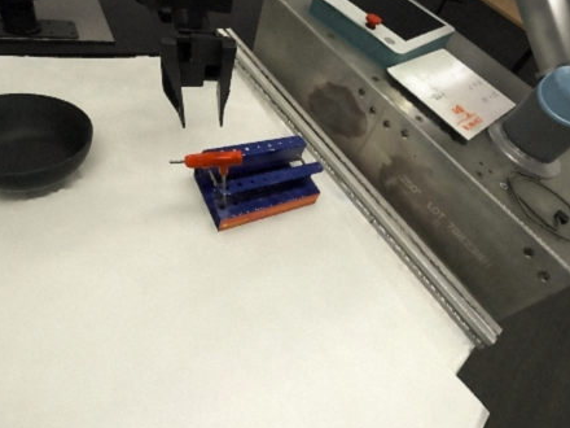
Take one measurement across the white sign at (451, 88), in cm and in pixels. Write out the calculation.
Real size: about 19.9 cm
Edge pixels: (415, 58), (491, 123)
Size in pixels = sqrt((491 - 415)^2 + (123 - 58)^2) = 100 px
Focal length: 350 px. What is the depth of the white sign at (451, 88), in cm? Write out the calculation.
Distance = focal length * real size / size in pixels = 350 * 19.9 / 100 = 69.6 cm
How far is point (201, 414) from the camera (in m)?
0.40
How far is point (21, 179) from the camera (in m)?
0.44
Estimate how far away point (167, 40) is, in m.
0.46
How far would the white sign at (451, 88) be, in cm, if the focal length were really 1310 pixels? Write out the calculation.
Distance = focal length * real size / size in pixels = 1310 * 19.9 / 100 = 260.7 cm
